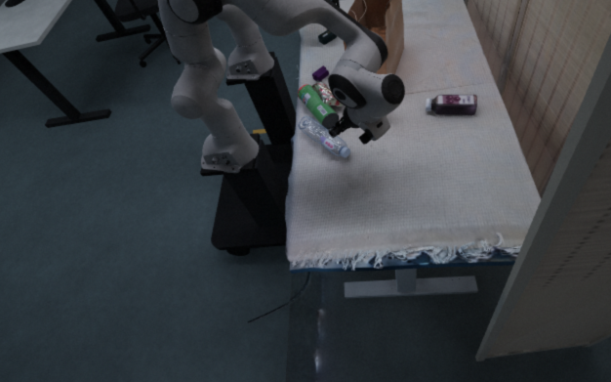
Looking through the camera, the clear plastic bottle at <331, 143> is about 48.6 inches away.
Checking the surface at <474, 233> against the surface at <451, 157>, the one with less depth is the surface at <474, 233>.
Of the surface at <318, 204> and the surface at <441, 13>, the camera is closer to the surface at <318, 204>.
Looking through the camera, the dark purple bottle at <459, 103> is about 47.9 inches away.
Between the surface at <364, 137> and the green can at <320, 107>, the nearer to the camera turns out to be the surface at <364, 137>.
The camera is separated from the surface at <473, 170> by 43.9 inches.
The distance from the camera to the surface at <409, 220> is 42.2 inches.
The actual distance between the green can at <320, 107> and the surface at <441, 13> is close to 29.5 inches.
